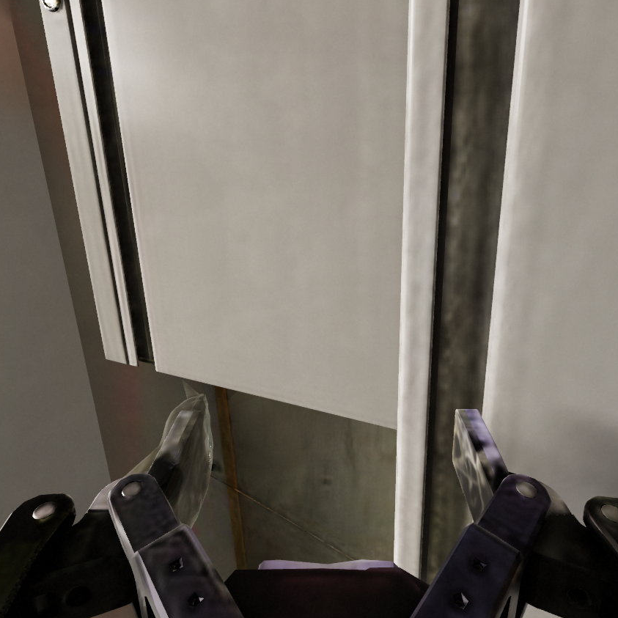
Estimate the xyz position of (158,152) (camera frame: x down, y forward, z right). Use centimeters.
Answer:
(-12.8, 34.3, -12.0)

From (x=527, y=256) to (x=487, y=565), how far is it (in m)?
0.09

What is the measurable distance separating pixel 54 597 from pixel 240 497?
5.933 ft

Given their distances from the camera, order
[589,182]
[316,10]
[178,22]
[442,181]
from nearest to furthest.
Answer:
[589,182] < [442,181] < [316,10] < [178,22]

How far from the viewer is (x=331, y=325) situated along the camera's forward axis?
33.6 cm

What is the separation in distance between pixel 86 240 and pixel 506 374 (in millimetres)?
391

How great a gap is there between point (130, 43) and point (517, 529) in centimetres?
37.8

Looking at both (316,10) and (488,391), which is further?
(316,10)

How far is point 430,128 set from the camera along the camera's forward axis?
137mm

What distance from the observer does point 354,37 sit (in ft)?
0.81

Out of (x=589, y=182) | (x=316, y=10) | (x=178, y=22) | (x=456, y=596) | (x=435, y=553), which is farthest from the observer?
(x=178, y=22)

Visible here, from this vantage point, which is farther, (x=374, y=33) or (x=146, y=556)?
(x=374, y=33)

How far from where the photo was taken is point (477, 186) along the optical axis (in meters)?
0.15

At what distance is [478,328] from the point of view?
17.2cm

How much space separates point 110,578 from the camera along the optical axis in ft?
0.37

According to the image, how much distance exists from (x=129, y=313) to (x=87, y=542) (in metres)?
0.34

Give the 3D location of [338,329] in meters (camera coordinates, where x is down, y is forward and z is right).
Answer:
(0.013, 0.335, 0.023)

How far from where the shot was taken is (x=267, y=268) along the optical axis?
0.34 m

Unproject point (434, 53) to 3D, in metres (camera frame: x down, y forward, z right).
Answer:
(-0.082, 0.127, 0.040)

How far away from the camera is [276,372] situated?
378 mm

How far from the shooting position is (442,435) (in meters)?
0.20

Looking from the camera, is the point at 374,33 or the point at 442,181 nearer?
the point at 442,181

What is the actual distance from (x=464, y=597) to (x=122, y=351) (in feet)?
1.39
